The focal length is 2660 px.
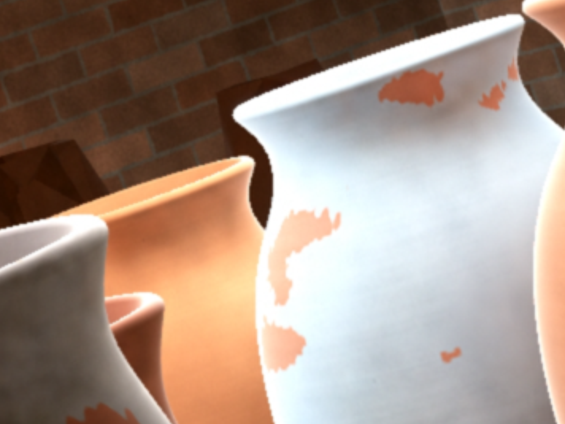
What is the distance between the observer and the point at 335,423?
2.677 metres

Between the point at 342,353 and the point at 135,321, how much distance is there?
3.323ft

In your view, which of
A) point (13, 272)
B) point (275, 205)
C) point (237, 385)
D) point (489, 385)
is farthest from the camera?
point (237, 385)

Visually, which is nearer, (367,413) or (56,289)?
(56,289)

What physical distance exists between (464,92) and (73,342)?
1630 millimetres

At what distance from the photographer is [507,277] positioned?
2.619 m

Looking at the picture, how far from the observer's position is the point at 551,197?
2346 mm

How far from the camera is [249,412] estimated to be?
296.5 cm

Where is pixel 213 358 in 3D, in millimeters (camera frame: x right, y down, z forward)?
(-77, 163, 2970)

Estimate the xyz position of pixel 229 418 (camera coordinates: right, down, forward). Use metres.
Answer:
(-0.059, 0.229, 2.960)

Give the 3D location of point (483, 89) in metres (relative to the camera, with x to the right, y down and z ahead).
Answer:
(0.203, -0.124, 2.699)

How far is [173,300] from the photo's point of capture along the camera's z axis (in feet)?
9.830

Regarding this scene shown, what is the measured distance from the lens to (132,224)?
299.6 cm

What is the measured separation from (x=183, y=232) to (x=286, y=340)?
1.127 ft

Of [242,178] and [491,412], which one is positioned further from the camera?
[242,178]

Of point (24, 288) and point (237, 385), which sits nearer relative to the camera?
point (24, 288)

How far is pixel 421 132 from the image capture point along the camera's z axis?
2668mm

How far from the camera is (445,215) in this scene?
2.634 metres

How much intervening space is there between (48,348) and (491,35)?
166.5 cm

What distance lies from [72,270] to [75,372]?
0.136ft

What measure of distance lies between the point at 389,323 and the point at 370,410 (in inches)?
3.59

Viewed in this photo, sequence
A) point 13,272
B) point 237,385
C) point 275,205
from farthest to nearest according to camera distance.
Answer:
point 237,385 > point 275,205 > point 13,272

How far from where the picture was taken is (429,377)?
8.584ft
